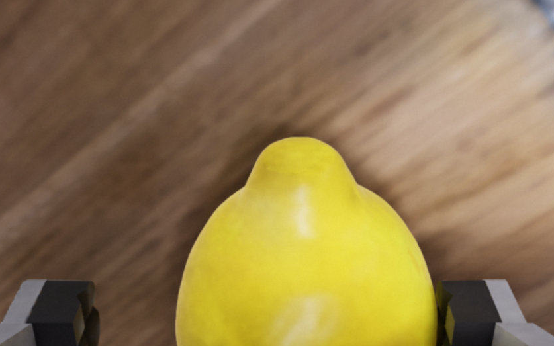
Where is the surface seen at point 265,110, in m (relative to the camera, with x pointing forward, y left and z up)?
(0.176, 0.003, 0.015)

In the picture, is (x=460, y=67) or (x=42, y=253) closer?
(x=460, y=67)

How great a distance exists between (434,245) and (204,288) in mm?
73

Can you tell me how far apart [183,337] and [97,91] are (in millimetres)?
62

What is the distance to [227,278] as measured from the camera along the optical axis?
14.3 centimetres

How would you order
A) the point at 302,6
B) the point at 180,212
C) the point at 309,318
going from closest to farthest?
the point at 309,318
the point at 302,6
the point at 180,212

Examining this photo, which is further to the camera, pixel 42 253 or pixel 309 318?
pixel 42 253

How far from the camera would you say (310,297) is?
0.448ft

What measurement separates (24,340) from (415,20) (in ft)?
0.35

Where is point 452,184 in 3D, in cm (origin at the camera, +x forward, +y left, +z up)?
(18.4, -4.4, -0.3)

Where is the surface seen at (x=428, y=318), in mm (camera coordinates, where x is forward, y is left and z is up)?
(153, -32, -30)

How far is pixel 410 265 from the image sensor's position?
0.15 m

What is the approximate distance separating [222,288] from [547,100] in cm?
9.0

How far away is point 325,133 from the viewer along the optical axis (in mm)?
179

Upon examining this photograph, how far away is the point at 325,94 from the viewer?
17.4 centimetres

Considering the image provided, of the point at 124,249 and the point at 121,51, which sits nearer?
the point at 121,51

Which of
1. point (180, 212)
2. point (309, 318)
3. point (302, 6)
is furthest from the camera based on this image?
point (180, 212)

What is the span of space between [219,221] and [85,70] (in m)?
0.05

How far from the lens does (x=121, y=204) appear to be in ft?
0.62

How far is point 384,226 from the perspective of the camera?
149 millimetres

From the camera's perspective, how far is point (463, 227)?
0.19 m

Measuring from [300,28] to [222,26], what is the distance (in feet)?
0.06

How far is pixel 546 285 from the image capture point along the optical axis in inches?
7.77
